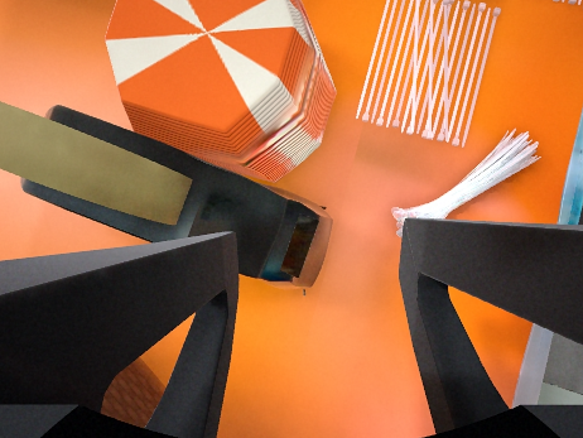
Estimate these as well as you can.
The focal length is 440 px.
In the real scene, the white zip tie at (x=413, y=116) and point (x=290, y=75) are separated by 10.6 centimetres, point to point.
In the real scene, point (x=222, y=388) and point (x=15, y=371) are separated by 5.8 centimetres, point to point.
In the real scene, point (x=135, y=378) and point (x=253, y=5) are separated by 22.0 centimetres, point to point.
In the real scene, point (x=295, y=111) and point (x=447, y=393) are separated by 19.3 centimetres, point to point.
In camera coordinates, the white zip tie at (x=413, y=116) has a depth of 29.2 centimetres.
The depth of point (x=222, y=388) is 8.0 centimetres.
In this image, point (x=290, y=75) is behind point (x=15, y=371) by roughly 19.8 centimetres.
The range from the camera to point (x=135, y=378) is 26.9 centimetres.
